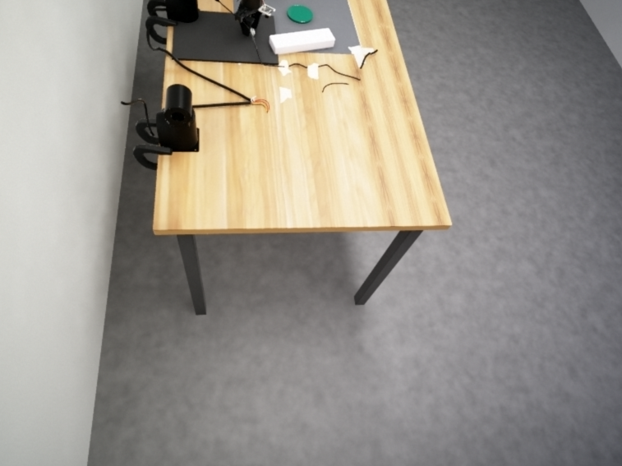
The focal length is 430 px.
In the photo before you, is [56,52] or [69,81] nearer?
[56,52]

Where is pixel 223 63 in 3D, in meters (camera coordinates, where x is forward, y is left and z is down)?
(1.267, 0.258, -0.497)

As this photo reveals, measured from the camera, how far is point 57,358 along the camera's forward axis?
3.750 feet

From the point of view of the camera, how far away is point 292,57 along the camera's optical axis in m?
1.327

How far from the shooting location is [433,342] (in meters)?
1.737

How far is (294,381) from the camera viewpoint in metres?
1.580

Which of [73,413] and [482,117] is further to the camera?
[482,117]

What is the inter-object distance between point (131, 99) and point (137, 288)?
97.6 centimetres

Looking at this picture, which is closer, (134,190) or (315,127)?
(315,127)

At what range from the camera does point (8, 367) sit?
0.894 meters

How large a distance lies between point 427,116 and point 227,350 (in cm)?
161.7

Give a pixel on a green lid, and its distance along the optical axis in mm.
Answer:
(306, 15), 1420 mm

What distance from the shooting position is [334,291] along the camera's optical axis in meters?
1.775

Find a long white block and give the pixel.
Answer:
(287, 47)

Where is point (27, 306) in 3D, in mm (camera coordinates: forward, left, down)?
(982, 644, 168)

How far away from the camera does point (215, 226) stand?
101.0cm

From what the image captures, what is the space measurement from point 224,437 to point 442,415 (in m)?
0.795

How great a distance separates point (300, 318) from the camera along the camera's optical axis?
1698 millimetres

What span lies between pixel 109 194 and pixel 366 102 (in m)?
1.054
